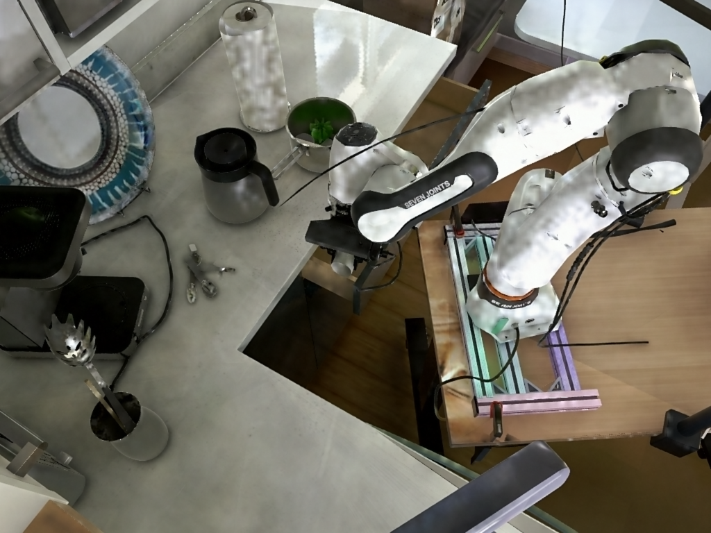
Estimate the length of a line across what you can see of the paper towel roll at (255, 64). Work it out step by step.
Real span ~ 12.3 cm
Edges: (231, 69), (281, 60)
Apparent span = sqrt((281 - 231)**2 + (69 - 60)**2) = 51 px
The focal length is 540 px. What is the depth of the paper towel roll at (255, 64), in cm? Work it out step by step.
Depth = focal length * real span / apparent span = 540 * 12.3 / 51 = 130.2 cm
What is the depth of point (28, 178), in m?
1.122
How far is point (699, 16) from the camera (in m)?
1.067
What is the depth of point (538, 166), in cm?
256.5
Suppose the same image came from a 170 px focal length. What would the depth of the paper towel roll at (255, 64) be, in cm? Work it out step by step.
Depth = focal length * real span / apparent span = 170 * 12.3 / 51 = 41.0 cm
